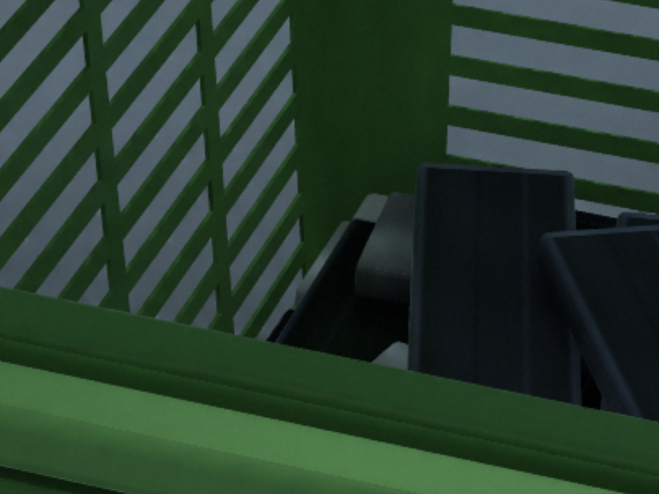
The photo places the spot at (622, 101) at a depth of 73 cm.
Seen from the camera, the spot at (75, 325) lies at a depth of 38 cm.
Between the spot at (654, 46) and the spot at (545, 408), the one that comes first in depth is the spot at (545, 408).
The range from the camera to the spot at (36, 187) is 83 cm.
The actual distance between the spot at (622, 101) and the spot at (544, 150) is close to 12 cm.
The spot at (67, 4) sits 91 cm from the camera.
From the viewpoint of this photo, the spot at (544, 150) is 85 cm away.
